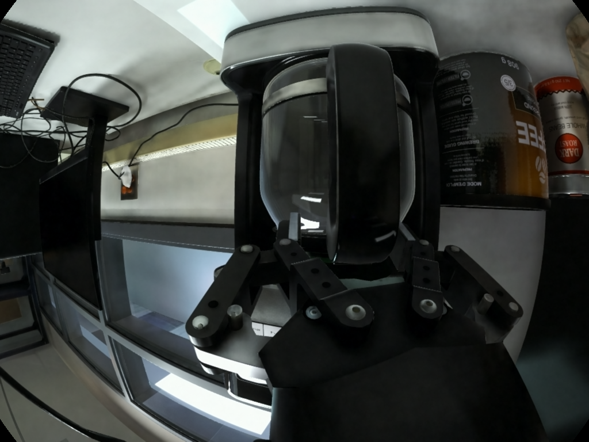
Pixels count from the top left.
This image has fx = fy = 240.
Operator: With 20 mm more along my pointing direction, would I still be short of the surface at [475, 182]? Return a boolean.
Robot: true
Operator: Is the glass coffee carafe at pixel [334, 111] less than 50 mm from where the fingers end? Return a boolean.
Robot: false
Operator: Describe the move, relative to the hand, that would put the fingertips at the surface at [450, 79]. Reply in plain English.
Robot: 127 mm to the right, 126 mm up and 87 mm forward in the hand's frame.
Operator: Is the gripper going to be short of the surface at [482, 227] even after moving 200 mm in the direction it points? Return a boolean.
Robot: false
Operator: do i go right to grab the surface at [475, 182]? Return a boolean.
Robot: true
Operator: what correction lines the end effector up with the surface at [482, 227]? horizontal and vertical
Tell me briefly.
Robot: Approximately 282 mm to the right and 78 mm down.
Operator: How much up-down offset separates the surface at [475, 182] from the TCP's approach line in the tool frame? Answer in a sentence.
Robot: It's 28 mm up.
